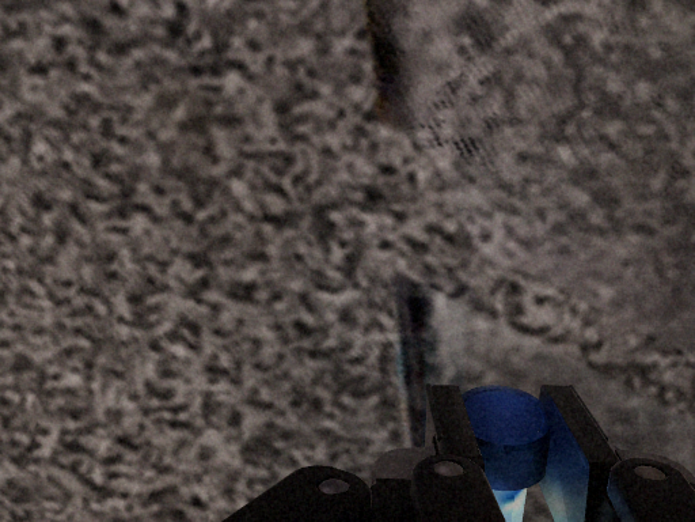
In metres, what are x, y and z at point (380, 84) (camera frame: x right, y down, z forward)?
(0.009, -0.046, 0.200)

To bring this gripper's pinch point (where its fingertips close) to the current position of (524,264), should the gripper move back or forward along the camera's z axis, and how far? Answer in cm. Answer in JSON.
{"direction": "forward", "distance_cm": 4.4}

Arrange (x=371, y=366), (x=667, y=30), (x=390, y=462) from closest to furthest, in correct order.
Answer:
(x=390, y=462) → (x=667, y=30) → (x=371, y=366)

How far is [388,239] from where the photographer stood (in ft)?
0.687

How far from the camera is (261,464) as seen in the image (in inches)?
8.90

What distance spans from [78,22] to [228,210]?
6.2cm

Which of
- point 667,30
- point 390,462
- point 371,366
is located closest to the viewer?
point 390,462

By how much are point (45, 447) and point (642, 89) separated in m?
0.197

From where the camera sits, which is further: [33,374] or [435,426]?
[33,374]

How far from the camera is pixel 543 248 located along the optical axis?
209 millimetres

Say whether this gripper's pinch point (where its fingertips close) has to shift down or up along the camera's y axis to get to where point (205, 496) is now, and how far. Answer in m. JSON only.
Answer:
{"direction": "down", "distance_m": 0.034}

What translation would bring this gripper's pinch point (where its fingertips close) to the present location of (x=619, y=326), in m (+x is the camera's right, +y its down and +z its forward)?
(0.044, -0.018, 0.048)

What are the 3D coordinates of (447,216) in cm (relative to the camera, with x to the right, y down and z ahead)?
(2.7, -1.2, 20.7)

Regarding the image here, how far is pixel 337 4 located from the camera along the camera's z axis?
195 millimetres

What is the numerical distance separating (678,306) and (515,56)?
8.3 centimetres

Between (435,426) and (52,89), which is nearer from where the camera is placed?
(435,426)

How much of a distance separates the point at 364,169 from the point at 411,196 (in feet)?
0.049

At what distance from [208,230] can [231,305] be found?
0.022m

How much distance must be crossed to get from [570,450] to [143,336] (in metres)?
0.127

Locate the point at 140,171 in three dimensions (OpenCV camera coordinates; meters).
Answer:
(-0.056, -0.024, 0.206)

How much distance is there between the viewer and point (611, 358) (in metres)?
0.216

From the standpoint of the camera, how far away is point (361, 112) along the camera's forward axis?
0.661 feet

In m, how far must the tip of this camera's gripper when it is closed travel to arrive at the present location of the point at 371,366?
0.058

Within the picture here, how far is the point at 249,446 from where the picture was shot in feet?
0.738

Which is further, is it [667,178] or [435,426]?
[667,178]

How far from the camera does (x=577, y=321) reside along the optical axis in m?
0.214

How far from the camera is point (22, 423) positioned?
22.5 cm
